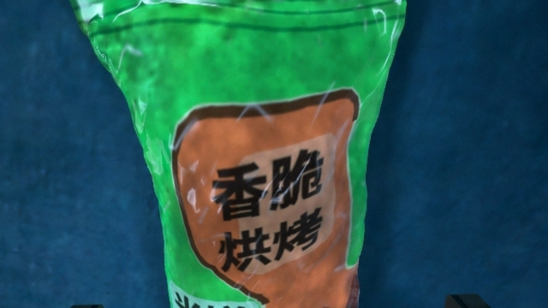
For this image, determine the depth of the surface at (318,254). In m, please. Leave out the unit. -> 0.175
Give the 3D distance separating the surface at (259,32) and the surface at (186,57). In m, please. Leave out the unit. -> 0.023
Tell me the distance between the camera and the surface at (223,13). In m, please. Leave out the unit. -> 0.166
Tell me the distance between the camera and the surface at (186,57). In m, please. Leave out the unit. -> 0.164
